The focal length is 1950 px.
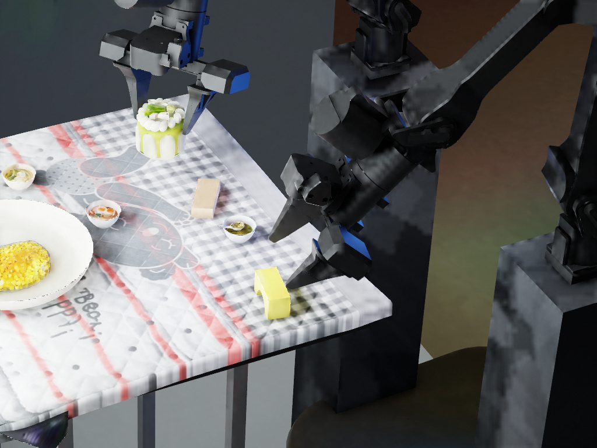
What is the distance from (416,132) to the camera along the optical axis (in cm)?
214.9

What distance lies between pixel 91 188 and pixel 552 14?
66.0 centimetres

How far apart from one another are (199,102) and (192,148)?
6.08 inches

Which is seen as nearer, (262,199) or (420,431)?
(262,199)

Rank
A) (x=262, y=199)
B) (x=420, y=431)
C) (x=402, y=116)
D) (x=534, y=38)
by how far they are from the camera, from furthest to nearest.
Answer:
1. (x=420, y=431)
2. (x=402, y=116)
3. (x=262, y=199)
4. (x=534, y=38)

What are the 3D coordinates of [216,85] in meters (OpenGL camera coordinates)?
(-0.099, 0.167, -2.359)

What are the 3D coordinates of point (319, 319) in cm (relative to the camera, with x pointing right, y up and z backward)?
(2.5, -11.1, -226.7)

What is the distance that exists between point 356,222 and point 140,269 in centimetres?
28.0

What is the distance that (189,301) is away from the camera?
2281mm

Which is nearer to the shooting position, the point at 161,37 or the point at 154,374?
the point at 154,374

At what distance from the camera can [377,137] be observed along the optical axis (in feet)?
7.08

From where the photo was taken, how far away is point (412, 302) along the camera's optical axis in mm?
2930

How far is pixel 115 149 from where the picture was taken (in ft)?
8.29

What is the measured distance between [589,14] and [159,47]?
528 millimetres

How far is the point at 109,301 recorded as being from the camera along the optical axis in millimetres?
2275

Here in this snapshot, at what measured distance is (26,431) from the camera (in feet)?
6.92

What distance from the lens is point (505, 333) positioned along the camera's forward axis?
2.44 m
